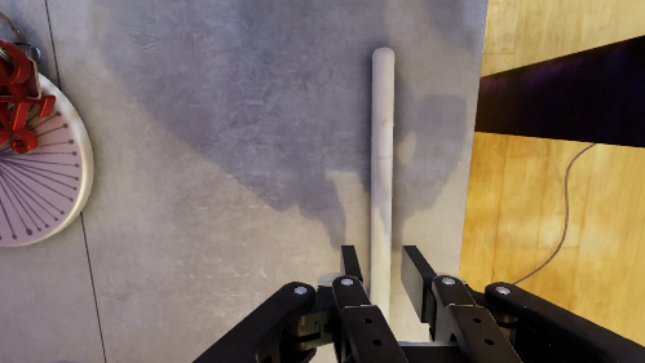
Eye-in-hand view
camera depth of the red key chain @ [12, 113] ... 14.7cm
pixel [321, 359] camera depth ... 19.8cm
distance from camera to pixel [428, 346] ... 9.0cm
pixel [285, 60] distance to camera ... 15.9cm
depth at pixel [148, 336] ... 19.4cm
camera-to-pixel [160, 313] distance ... 19.1cm
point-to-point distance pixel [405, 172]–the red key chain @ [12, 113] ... 19.9cm
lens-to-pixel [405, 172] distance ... 17.2cm
